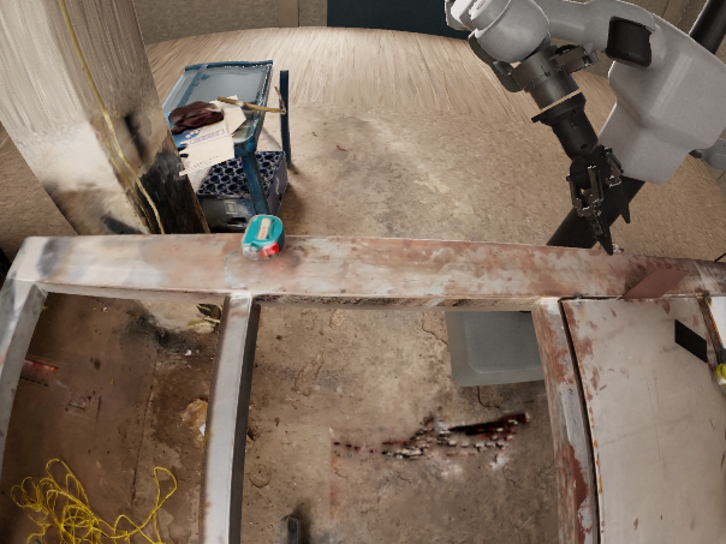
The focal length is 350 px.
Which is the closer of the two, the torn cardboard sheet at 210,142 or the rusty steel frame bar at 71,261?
The rusty steel frame bar.
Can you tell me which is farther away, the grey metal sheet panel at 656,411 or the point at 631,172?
The point at 631,172 is the more distant one.
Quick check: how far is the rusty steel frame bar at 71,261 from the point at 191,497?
It's about 106.5 cm.
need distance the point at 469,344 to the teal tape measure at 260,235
I'd say 95.6 cm.
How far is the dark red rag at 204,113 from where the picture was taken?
Around 103.4 cm.
